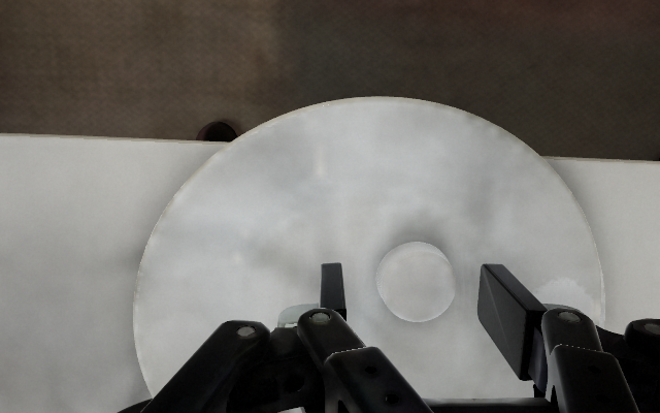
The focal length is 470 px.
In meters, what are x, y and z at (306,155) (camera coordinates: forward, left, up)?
(0.156, 0.008, 0.017)

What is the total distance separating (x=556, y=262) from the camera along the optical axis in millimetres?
172

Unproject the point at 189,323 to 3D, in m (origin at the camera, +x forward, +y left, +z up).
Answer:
(0.174, 0.053, -0.044)

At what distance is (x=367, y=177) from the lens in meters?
0.165

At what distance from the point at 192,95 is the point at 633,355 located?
88.4 cm

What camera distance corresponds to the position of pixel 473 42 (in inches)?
34.40

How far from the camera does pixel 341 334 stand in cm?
11.1

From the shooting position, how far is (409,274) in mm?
169

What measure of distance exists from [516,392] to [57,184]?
7.85 inches

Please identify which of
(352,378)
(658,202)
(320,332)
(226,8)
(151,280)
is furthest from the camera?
(226,8)

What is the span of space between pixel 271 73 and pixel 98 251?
749 millimetres

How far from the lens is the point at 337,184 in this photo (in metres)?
0.166

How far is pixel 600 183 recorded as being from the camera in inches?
7.10

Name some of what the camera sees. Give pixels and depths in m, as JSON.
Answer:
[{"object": "small white cap", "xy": [402, 282], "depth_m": 0.169}]

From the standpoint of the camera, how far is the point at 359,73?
0.886m

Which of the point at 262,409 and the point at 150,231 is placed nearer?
the point at 262,409

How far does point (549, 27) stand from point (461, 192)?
0.855m

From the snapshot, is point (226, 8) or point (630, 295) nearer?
point (630, 295)
